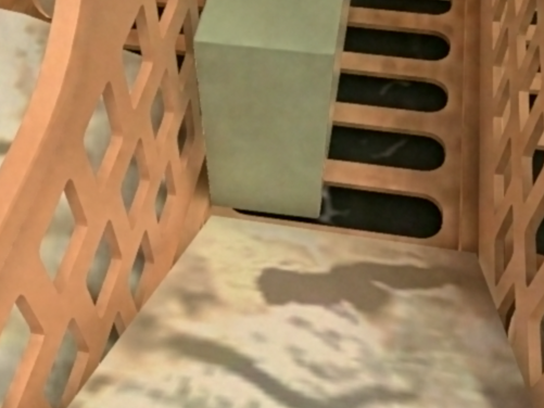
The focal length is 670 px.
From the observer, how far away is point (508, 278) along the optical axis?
143mm

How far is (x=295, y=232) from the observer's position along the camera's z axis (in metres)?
0.18

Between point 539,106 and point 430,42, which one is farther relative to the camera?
point 430,42

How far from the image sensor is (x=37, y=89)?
9.4cm

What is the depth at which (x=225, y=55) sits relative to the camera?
0.15 m

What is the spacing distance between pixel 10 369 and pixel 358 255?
3.34 inches

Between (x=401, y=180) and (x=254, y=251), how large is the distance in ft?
0.18

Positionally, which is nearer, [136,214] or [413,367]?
[413,367]

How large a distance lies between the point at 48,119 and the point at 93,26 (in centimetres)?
2.1

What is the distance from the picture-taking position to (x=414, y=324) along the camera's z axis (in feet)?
0.44

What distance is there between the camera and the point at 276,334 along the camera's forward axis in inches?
4.85

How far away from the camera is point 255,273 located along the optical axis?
0.490 feet

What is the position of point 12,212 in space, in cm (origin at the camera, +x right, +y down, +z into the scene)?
(-3.2, 0.1, 8.4)

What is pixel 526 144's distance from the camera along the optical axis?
148 mm

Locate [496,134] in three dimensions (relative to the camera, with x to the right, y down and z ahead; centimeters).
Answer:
(6.0, -1.8, 18.4)
